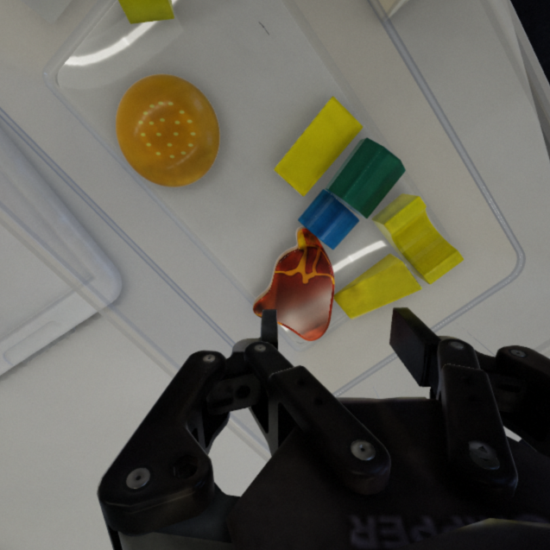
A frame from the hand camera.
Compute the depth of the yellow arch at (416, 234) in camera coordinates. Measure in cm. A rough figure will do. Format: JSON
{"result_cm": 24}

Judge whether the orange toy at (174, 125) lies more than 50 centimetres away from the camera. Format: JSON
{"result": false}

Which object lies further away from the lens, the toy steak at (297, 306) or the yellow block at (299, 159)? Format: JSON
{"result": "toy steak"}

